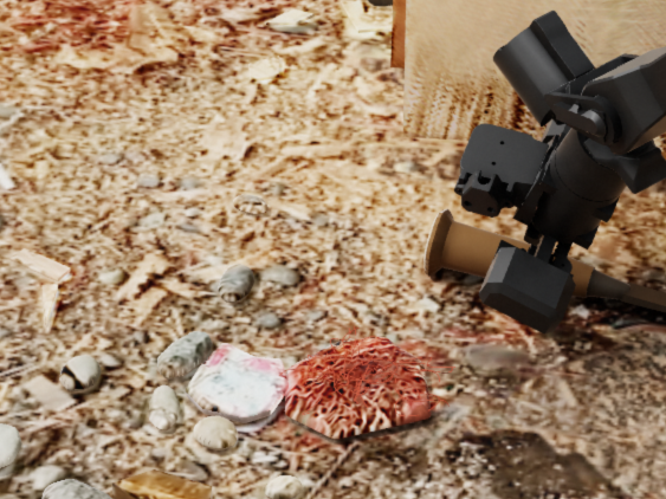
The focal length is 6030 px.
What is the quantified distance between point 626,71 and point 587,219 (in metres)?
0.174

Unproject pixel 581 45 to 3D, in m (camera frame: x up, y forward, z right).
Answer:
(0.152, 4.507, 0.186)

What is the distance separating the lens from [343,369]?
173.60 inches

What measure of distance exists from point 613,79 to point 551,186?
14.4 cm

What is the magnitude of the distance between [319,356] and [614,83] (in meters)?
0.336

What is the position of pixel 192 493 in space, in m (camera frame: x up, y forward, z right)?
(-0.175, 4.308, -0.101)

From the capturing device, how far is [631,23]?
14.732 ft

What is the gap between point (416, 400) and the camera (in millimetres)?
4392

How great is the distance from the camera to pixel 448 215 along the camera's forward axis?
450.6cm

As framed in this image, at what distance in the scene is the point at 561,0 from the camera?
4482 millimetres

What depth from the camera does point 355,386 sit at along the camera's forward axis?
4400 millimetres

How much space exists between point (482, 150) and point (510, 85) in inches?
5.72

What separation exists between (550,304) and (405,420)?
0.135 metres

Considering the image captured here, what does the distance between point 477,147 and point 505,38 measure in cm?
13.5

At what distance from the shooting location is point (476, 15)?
449.8cm

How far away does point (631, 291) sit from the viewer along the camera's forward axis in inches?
176.56

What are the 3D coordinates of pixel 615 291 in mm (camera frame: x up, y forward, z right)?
(-31, 4483, 210)

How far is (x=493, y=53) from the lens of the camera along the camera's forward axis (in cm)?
451.8
